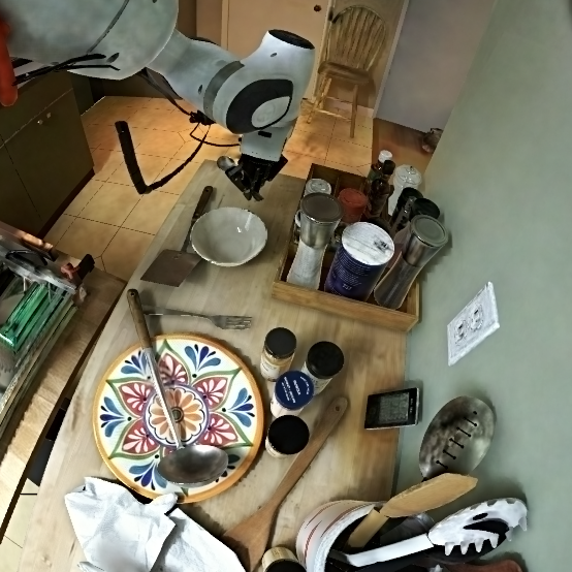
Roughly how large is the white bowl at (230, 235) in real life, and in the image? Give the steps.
Actual span ≈ 14.5 cm
Edge pixels: (189, 236), (267, 236)
Span in the image = 267 - 189 = 78 px
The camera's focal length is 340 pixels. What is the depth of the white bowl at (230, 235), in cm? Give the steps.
Depth = focal length · actual span / span in the image = 340 · 14.5 / 78 = 63.2 cm
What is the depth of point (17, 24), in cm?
11.1
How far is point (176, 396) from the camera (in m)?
0.485
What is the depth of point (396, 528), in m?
0.338
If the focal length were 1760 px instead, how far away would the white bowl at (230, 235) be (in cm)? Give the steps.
Depth = focal length · actual span / span in the image = 1760 · 14.5 / 78 = 327.2 cm
